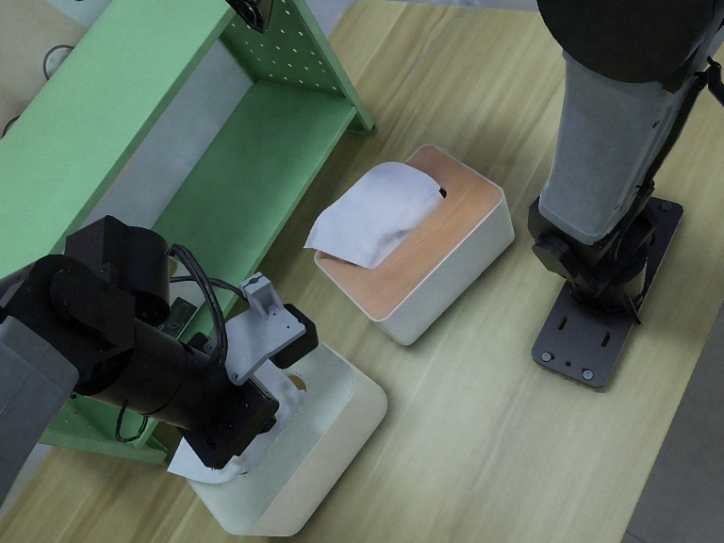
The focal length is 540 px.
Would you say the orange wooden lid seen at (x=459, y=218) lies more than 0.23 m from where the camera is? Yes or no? Yes
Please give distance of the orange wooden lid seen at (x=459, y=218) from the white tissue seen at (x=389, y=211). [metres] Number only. 0.072
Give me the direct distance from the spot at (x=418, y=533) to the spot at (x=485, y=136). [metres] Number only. 0.454
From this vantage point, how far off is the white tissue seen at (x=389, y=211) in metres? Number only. 0.550
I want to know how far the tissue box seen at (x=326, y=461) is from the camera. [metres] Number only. 0.510
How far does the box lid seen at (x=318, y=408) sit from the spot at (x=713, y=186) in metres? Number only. 0.442
